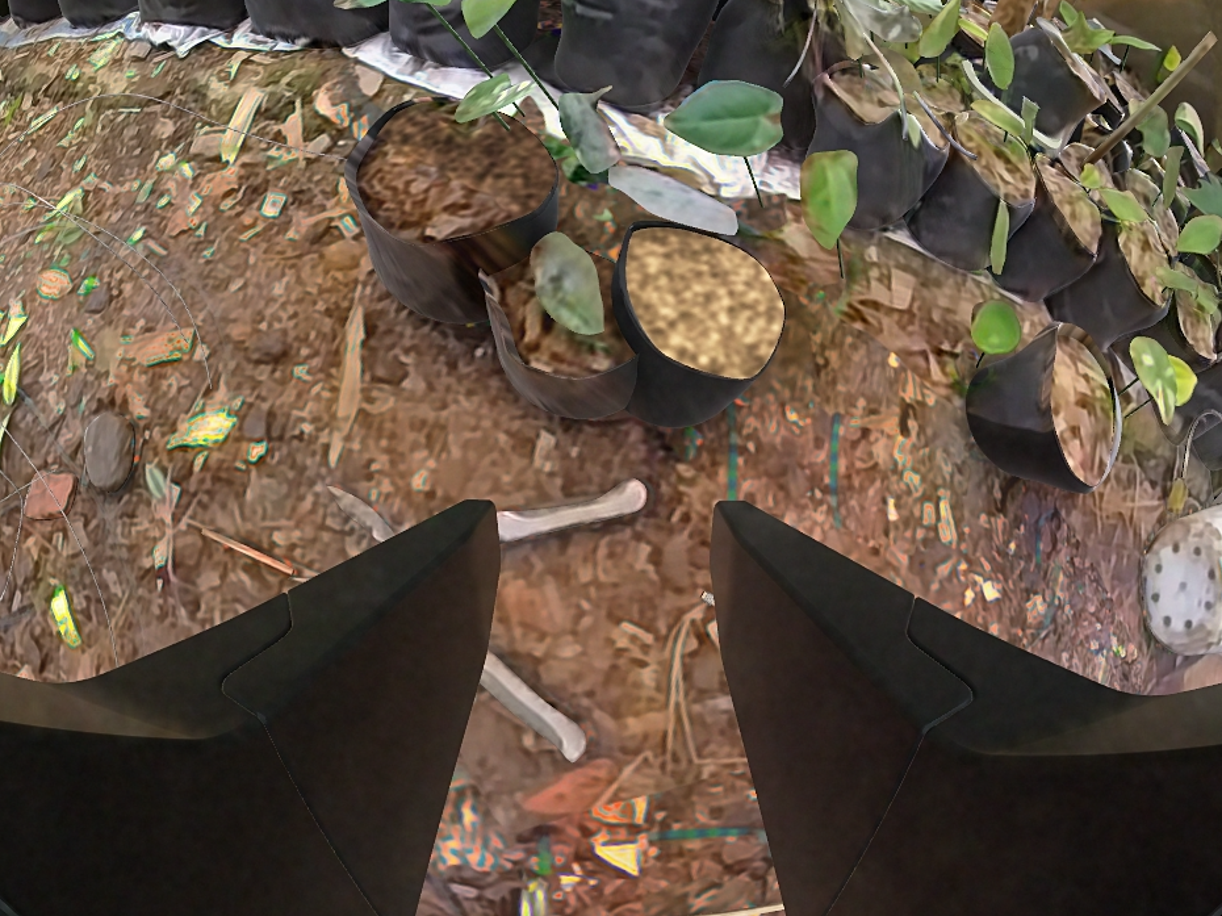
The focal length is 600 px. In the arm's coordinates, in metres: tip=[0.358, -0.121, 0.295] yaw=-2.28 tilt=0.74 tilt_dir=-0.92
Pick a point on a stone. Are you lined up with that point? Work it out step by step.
Stone: pixel (112, 473)
Where the gripper would land if lowered straight down: (526, 624)
Gap right in the image ≈ -0.279 m
Gap up in the image ≈ 0.062 m
Image right, in the arm's axes = (cos(yaw), sin(yaw)) = (cos(-2.28), sin(-2.28)) = (-0.651, -0.759)
Image up, in the arm's axes = (-sin(yaw), cos(yaw)) = (0.759, -0.651)
Move = gap right · image right + gap up · image up = -0.279 · (-0.651, -0.759) + 0.062 · (0.759, -0.651) = (0.229, 0.171) m
Target = tip + move = (0.358, -0.121) + (0.229, 0.171) = (0.587, 0.050) m
Distance to move = √(0.229² + 0.171²) = 0.286 m
Lined up (within 0.02 m)? 0.286 ≥ 0.02, so no
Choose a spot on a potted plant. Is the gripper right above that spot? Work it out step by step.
Potted plant: pixel (879, 121)
Where the gripper would land if lowered straight down: (526, 624)
Gap right in the image ≈ 0.206 m
Gap up in the image ≈ 0.303 m
Image right, in the arm's axes = (cos(yaw), sin(yaw)) = (cos(-2.28), sin(-2.28)) = (-0.651, -0.759)
Image up, in the arm's axes = (-sin(yaw), cos(yaw)) = (0.759, -0.651)
Move = gap right · image right + gap up · image up = 0.206 · (-0.651, -0.759) + 0.303 · (0.759, -0.651) = (0.096, -0.354) m
Target = tip + move = (0.358, -0.121) + (0.096, -0.354) = (0.454, -0.475) m
Distance to move = √(0.096² + (-0.354)²) = 0.367 m
Lined up (within 0.02 m)? 0.367 ≥ 0.02, so no
